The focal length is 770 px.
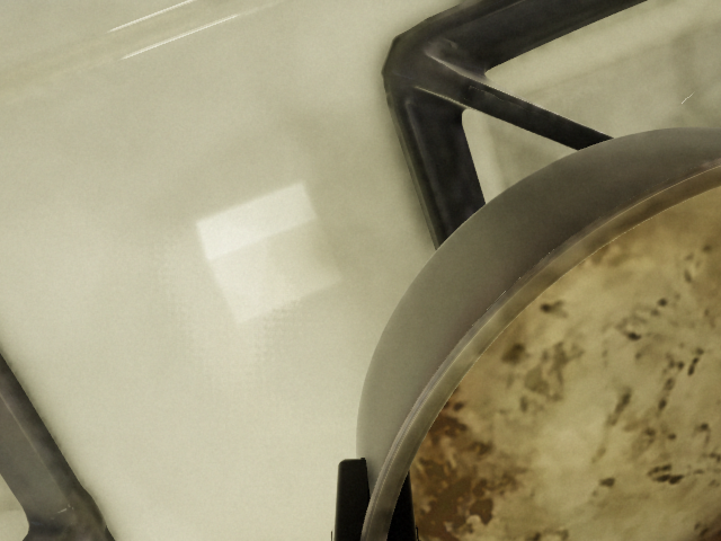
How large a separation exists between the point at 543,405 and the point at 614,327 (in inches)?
1.06

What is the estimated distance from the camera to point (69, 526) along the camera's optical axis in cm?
25.5

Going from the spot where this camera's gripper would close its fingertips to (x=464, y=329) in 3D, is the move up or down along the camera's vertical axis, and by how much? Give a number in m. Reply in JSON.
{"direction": "up", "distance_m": 0.038}

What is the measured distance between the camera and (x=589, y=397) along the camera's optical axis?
0.202 m

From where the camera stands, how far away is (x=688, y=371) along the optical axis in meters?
0.206

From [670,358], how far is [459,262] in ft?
0.266

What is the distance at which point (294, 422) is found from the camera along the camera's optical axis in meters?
0.271

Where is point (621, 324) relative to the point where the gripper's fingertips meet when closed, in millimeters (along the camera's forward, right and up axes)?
(28, 64, 35)

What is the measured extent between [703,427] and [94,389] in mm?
187

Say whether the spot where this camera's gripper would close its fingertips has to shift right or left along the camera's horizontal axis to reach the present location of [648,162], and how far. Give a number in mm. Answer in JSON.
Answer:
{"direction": "right", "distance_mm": 51}

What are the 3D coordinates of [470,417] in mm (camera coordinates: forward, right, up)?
(197, 28, -38)

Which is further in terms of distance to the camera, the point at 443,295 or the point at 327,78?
the point at 327,78

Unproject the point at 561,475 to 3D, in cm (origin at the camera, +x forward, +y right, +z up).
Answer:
(21.0, 5.5, -5.6)

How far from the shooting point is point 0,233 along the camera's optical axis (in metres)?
0.229

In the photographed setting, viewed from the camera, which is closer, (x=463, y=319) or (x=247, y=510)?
(x=463, y=319)

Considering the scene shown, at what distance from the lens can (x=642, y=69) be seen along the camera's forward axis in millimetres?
278

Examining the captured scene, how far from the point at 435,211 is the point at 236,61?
0.076 metres

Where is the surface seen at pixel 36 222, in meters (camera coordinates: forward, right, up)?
(0.229, -0.096, 0.014)

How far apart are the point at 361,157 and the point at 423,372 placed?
0.115m

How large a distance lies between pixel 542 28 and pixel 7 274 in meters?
0.178

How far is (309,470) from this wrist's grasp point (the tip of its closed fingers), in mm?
117

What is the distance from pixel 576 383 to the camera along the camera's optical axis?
0.200 metres

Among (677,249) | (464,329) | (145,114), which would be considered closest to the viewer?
(464,329)

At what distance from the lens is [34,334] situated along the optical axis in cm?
24.2

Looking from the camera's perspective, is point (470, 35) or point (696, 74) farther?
point (696, 74)

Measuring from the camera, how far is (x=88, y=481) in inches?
10.41

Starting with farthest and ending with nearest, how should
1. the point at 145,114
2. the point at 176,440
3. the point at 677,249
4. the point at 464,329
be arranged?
the point at 176,440
the point at 145,114
the point at 677,249
the point at 464,329
